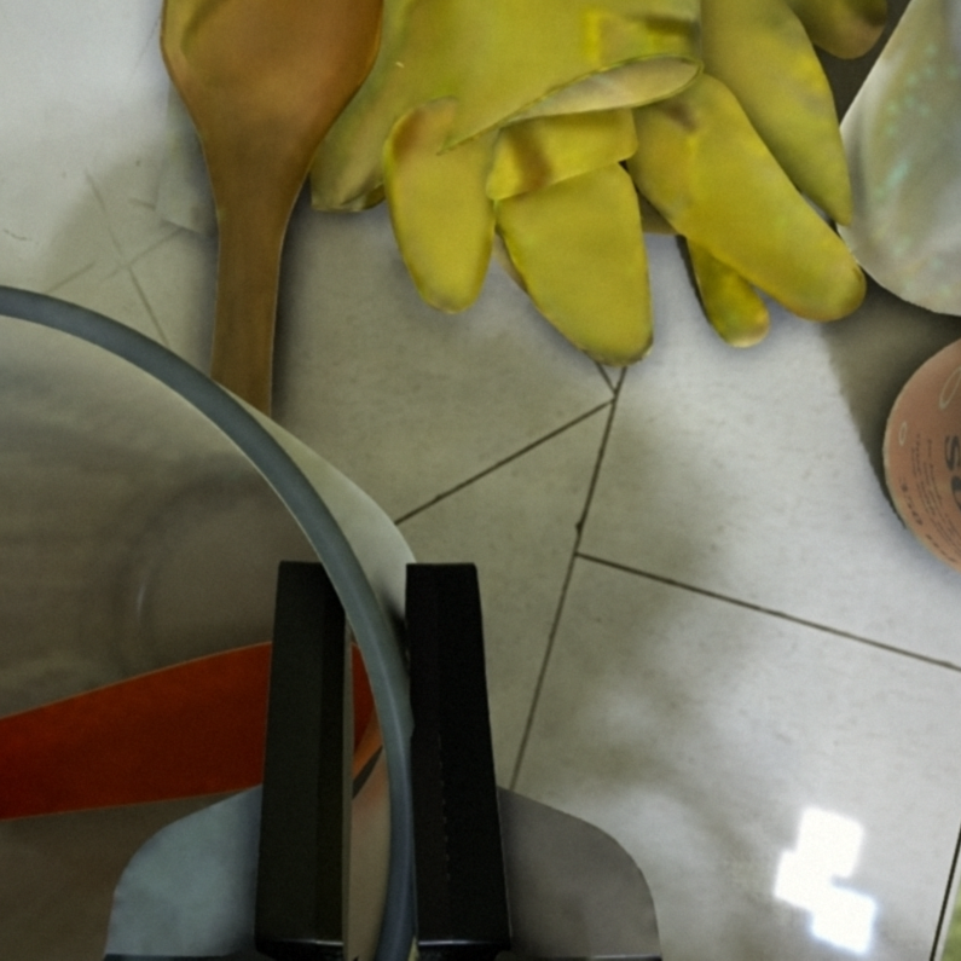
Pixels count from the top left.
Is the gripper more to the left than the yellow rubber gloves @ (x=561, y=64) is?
Yes.

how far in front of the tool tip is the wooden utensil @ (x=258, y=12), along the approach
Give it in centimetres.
24.9

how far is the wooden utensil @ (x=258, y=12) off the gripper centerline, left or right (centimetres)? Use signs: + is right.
-3.4

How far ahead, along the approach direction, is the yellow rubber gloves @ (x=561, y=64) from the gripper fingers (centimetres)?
17.6

